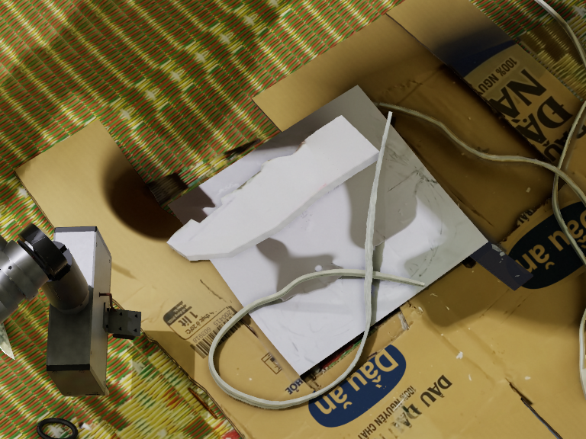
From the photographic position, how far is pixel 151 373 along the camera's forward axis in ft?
7.530

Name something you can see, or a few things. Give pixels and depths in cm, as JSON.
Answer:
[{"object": "long thin strip", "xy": [555, 191], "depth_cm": 236.9}, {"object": "white foam board offcut", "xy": [223, 229], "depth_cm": 234.9}]

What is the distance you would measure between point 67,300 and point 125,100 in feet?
1.517

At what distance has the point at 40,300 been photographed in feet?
7.644

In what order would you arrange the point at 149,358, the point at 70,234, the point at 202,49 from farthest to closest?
1. the point at 202,49
2. the point at 149,358
3. the point at 70,234

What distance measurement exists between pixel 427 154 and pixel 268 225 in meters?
0.206

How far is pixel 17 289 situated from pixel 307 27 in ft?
2.223

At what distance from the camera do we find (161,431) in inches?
89.28

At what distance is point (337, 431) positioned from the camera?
2.259 meters

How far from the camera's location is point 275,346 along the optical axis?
7.516 feet

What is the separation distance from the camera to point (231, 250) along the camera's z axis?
7.671 ft

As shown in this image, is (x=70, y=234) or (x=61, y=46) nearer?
(x=70, y=234)

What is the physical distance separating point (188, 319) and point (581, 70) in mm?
556

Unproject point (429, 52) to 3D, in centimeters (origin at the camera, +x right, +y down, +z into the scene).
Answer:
(16.0, -19.7, 245.8)

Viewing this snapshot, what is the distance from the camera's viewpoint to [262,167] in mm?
2385

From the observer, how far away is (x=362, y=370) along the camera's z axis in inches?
90.09

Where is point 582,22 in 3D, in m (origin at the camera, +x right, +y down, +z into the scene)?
(0.344, -0.234, 2.482)

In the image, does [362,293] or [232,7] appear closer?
[362,293]
